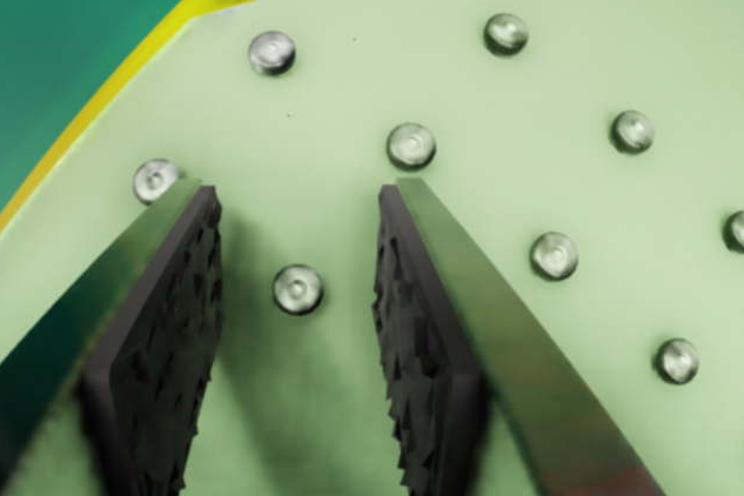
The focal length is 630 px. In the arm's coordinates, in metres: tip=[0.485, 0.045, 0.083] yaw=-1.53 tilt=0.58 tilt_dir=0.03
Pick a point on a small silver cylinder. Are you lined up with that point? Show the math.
Small silver cylinder: at (305, 289)
Spot straight below the gripper: (300, 266)
Offset right in the picture ≈ 0.001 m
Offset up in the picture ≈ -0.004 m
Picture right, in the arm's axes = (cos(yaw), sin(yaw)) = (cos(-1.53), sin(-1.53)) = (0.041, -0.999)
Picture up, in the arm's axes = (-sin(yaw), cos(yaw)) = (0.999, 0.041)
Move = offset right × picture right + offset up × picture up = 0.001 × (0.041, -0.999) + (-0.004) × (0.999, 0.041) = (-0.004, -0.001) m
New position = tip + move = (0.485, 0.045) + (-0.004, -0.001) = (0.481, 0.044) m
Distance to move = √((-0.004)² + (-0.001)²) = 0.004 m
Lined up (within 0.02 m)? 0.004 < 0.02, so yes
